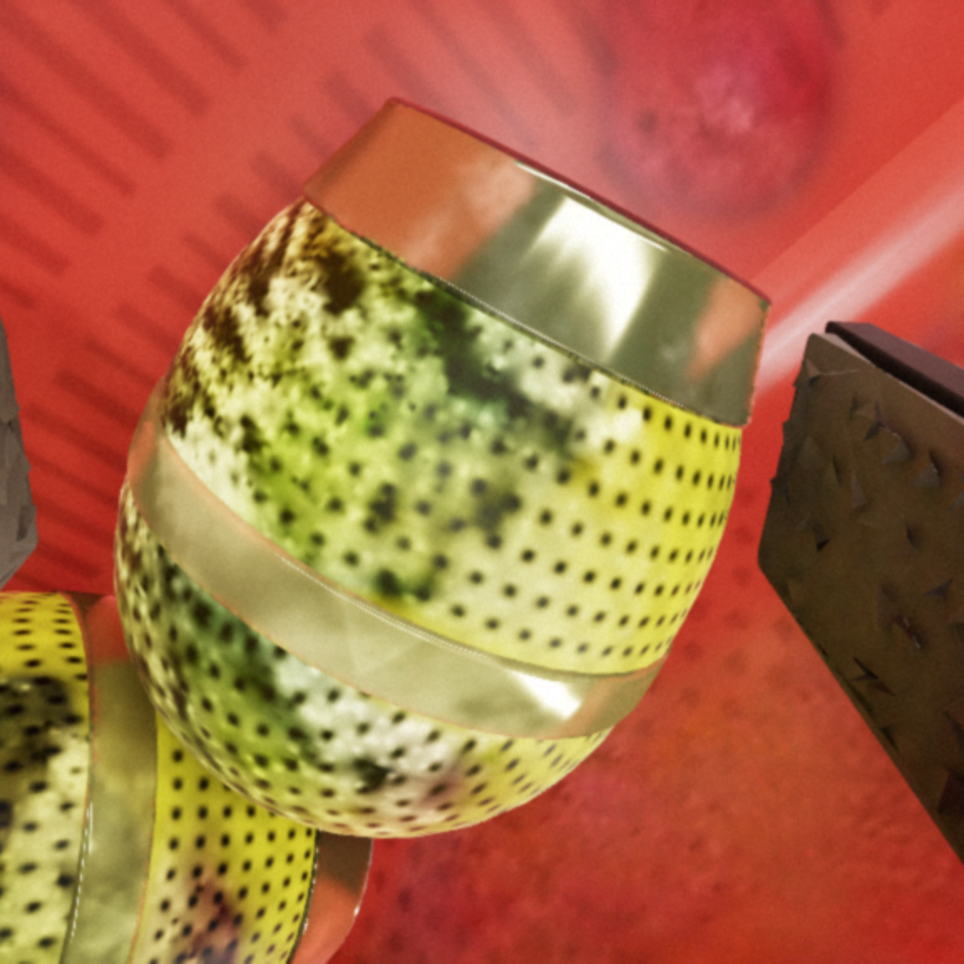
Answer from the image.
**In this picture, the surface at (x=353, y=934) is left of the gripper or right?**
left

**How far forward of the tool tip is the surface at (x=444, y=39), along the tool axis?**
0.8 in

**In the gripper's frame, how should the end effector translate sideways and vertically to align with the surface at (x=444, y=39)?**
0.2 in right and 1.4 in up

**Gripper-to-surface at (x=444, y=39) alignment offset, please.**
0.2 in right and 1.4 in up

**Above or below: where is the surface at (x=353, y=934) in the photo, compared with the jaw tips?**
below

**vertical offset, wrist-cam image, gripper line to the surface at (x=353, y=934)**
3.1 in down

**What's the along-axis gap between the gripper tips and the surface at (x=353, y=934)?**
0.3 in

